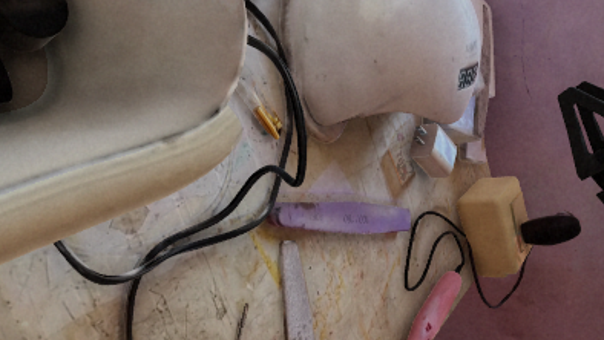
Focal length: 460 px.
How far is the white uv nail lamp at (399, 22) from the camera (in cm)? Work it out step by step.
Actual span ≈ 15.3 cm
Edges: (280, 41), (474, 11)
Apparent span = √((474 - 280)² + (41 - 11)²) = 196 px
Depth = focal length · actual span / apparent span = 460 · 15.3 / 196 = 35.9 cm
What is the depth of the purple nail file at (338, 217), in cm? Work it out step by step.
Actual span ≈ 2.5 cm
Edges: (338, 232), (339, 200)
Apparent span = √((339 - 338)² + (232 - 200)²) = 32 px
Depth = focal length · actual span / apparent span = 460 · 2.5 / 32 = 35.9 cm
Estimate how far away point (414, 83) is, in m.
0.337
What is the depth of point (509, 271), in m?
0.522
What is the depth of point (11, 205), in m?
0.099
